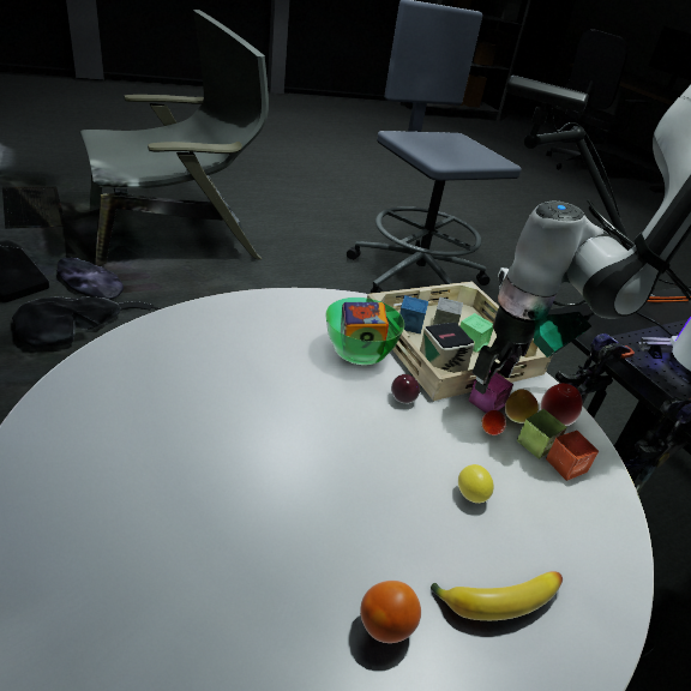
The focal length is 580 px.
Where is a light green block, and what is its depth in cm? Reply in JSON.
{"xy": [538, 425], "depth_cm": 99.8}
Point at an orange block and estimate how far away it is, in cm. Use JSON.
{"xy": [564, 452], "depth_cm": 97.2}
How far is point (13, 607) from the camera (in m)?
0.643
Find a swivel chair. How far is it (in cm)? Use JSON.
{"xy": [413, 60], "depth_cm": 252.6}
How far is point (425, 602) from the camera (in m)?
0.745
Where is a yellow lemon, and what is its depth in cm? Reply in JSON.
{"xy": [473, 480], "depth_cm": 86.8}
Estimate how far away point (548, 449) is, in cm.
102.0
